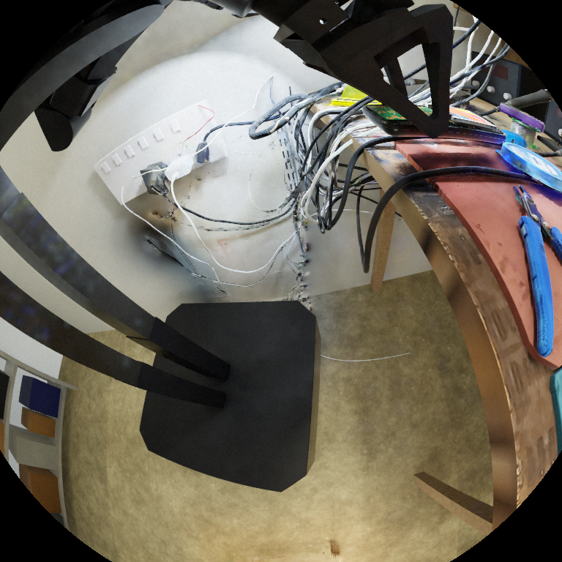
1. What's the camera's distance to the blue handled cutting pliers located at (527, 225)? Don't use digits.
Six centimetres.
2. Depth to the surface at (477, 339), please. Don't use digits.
Seven centimetres.
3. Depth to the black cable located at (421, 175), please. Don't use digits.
Eleven centimetres.
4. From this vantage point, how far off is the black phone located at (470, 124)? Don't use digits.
Nine centimetres.
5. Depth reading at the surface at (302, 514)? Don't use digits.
Fifty-one centimetres.
